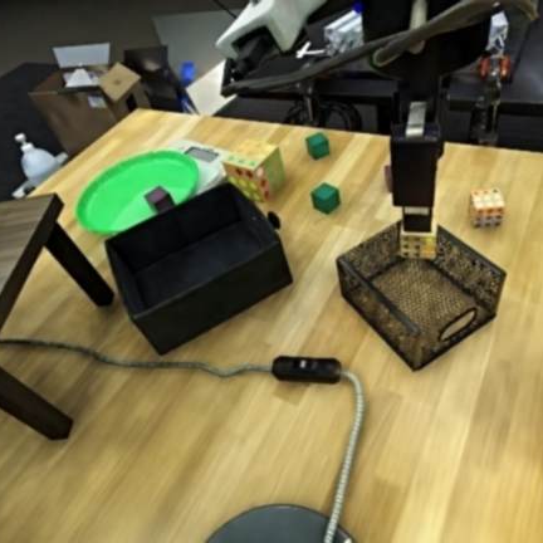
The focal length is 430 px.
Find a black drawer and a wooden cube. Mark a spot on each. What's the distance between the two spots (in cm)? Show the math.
Black drawer: pixel (231, 269), depth ≈ 42.3 cm
Wooden cube: pixel (258, 180), depth ≈ 55.8 cm
Gap across the image ≈ 11.7 cm
Depth gap = 55.8 − 42.3 = 13.5 cm
Straight-line distance = √(gap across the image² + depth gap²) = √(11.7² + 13.5²) = 17.9 cm
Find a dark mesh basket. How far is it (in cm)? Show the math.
Position in the image: (495, 269)
Opposite edges: (375, 234), (470, 334)
Span in pixels = √((470 − 375)² + (334 − 234)²) = 138 px
Real span ≈ 12.6 cm
Depth = focal length × real span / span in pixels = 430 × 12.6 / 138 = 39.3 cm
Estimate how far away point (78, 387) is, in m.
0.444
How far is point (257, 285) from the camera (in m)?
0.453
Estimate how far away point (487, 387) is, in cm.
36.2
